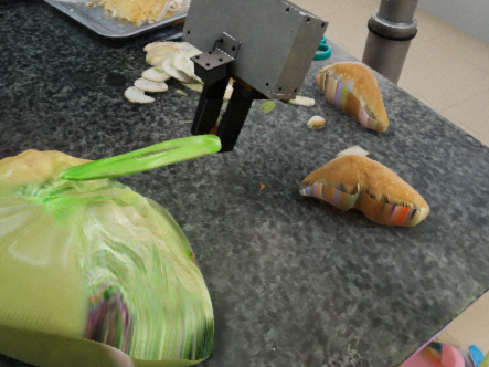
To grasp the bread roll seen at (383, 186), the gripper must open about 62 mm.
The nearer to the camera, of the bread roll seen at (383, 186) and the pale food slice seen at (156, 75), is the bread roll.
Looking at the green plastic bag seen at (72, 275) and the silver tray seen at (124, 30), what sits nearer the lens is the green plastic bag.
